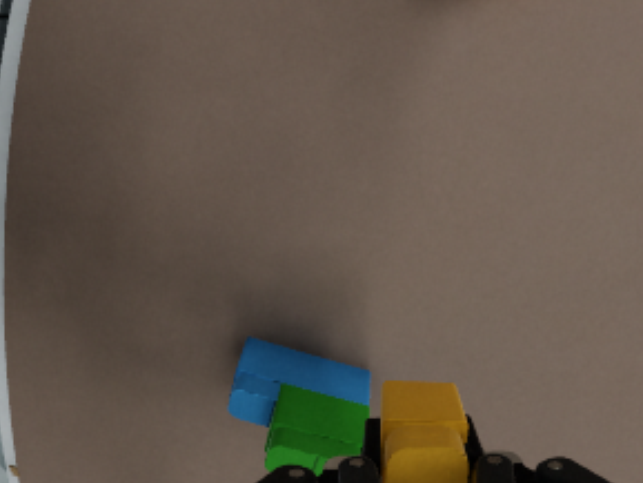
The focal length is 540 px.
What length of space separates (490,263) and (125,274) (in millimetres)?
254

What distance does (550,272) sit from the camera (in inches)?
13.39

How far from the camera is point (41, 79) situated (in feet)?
1.047

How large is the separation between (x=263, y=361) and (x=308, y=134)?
0.155 metres

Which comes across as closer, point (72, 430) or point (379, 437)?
point (379, 437)

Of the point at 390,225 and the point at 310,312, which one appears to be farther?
the point at 310,312

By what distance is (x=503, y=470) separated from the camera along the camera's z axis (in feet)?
0.482

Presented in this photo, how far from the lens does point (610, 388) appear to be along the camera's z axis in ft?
1.236

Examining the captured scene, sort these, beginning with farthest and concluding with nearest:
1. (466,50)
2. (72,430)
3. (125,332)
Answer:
(72,430) > (125,332) > (466,50)

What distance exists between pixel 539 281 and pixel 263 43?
234 millimetres

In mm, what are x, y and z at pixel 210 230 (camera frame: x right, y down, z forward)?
(-73, -7, 352)

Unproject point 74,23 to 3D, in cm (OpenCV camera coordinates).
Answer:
(-16.0, -13.6, 30.2)

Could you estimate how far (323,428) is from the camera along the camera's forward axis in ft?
1.055

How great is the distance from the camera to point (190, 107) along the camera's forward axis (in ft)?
1.046

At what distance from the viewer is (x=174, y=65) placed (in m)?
0.309

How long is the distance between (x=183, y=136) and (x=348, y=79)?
0.354ft

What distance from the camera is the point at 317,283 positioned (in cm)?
36.0
